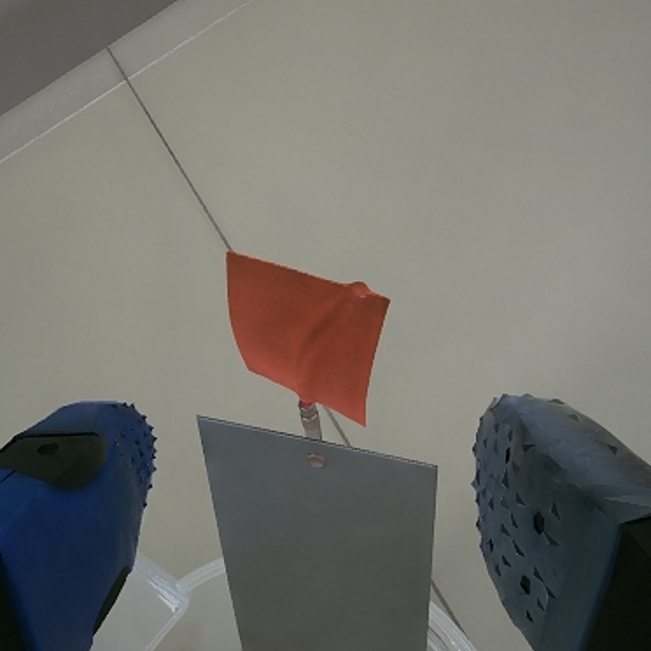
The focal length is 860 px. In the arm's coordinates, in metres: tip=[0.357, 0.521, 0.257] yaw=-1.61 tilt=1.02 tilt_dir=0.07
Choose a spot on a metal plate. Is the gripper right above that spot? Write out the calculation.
Metal plate: pixel (352, 532)
Where the gripper would land: (414, 492)
Offset right in the picture ≈ -0.003 m
Offset up in the picture ≈ -0.016 m
Picture right, in the arm's axes = (cos(yaw), sin(yaw)) = (cos(-1.61), sin(-1.61)) = (-0.039, -0.999)
Picture up, in the arm's axes = (-sin(yaw), cos(yaw)) = (0.999, -0.039)
Move = offset right × picture right + offset up × picture up = -0.003 × (-0.039, -0.999) + (-0.016) × (0.999, -0.039) = (-0.016, 0.004) m
New position = tip + move = (0.357, 0.521) + (-0.016, 0.004) = (0.341, 0.525) m
Distance to move = √((-0.016)² + 0.004²) = 0.016 m
Lined up (within 0.02 m)? 0.016 < 0.02, so yes
